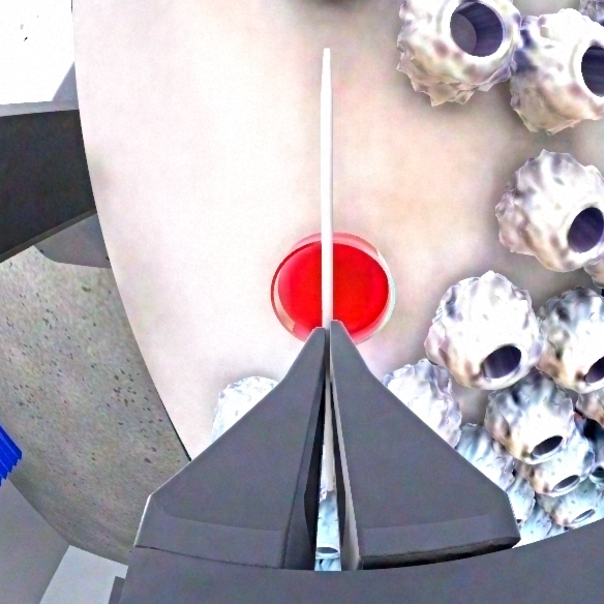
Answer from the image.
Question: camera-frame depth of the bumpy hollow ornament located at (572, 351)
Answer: About 11.3 cm.

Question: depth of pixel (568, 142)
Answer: About 10.8 cm.

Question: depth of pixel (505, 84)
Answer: About 10.2 cm.

